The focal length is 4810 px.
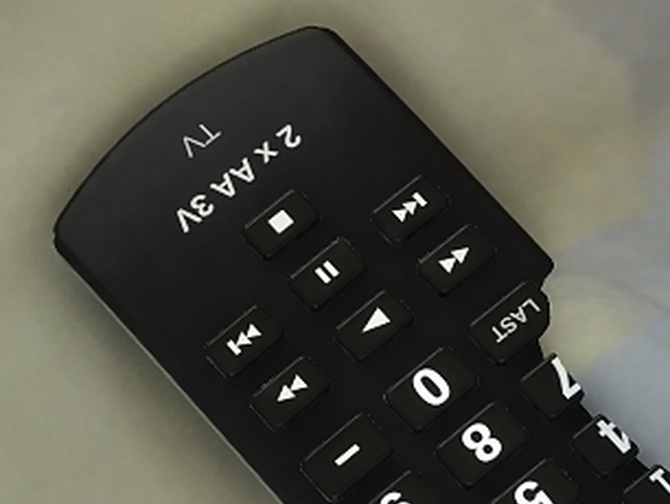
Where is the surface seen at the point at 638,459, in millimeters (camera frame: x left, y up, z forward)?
(-40, -27, 634)

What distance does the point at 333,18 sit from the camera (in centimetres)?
68.4

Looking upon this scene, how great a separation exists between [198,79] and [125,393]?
0.044m

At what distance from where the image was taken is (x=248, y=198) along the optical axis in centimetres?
65.6

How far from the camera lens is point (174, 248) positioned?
0.654m

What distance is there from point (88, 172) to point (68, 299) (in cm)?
1.8

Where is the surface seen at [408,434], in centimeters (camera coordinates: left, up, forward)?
(-1.0, -2.4, 63.9)

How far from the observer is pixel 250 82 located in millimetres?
665

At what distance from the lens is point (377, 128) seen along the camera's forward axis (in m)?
0.658

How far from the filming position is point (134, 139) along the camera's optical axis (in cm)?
66.4

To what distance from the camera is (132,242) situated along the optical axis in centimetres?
65.6

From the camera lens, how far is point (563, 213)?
0.655 metres

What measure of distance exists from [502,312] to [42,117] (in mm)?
77

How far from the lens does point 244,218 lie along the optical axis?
25.76 inches

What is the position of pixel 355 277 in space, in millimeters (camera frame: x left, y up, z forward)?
(-3, -3, 648)
